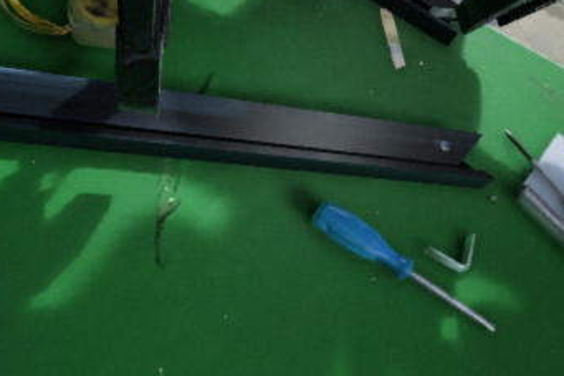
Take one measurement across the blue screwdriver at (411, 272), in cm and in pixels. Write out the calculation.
Real span: about 19.0 cm
Opposite edges: (317, 210), (494, 328)
Span in pixels = sqrt((494 - 317)^2 + (328 - 210)^2) = 213 px
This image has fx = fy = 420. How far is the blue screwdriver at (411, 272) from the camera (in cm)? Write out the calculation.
Distance = focal length * real span / span in pixels = 420 * 19.0 / 213 = 37.5 cm
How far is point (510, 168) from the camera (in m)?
0.484
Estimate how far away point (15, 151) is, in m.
0.338
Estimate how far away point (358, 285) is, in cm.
36.3
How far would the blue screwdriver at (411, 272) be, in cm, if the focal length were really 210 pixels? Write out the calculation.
Distance = focal length * real span / span in pixels = 210 * 19.0 / 213 = 18.7 cm
